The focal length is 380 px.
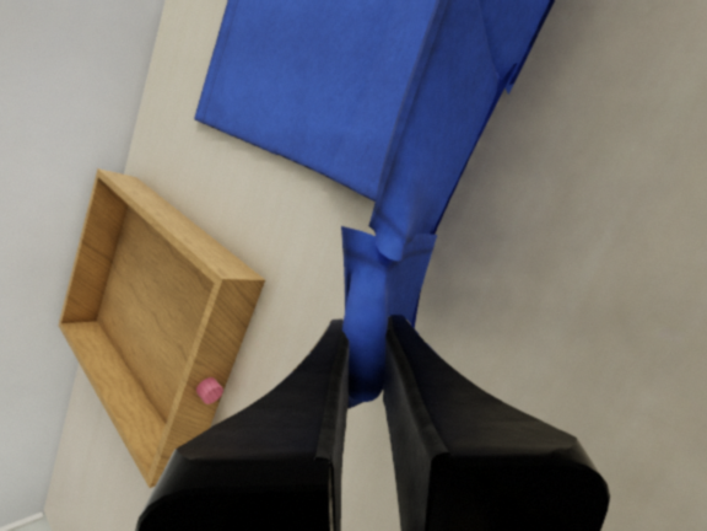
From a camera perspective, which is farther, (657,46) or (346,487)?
(346,487)

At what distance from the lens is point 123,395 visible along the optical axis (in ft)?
1.400

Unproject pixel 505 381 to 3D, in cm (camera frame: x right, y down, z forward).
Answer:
(8.6, 6.5, 21.2)

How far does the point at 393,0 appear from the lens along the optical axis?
265 mm

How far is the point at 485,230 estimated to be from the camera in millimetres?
223

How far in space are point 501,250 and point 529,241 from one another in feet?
0.052

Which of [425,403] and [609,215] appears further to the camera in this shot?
[609,215]

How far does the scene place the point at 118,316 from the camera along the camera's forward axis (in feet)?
1.605

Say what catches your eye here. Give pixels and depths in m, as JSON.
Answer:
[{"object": "box", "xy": [160, 288], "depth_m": 0.432}]

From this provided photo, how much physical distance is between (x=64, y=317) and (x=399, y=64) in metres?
0.506

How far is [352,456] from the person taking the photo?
27.1cm

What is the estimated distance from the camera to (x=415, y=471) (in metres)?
0.066

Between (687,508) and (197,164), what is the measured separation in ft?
1.483

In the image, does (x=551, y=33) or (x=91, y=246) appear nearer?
(x=551, y=33)

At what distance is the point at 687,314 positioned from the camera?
0.167 m

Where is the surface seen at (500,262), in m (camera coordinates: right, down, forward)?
(0.085, -0.002, 0.217)

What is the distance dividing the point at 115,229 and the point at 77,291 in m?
0.093

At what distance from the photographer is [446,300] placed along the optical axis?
0.772 feet
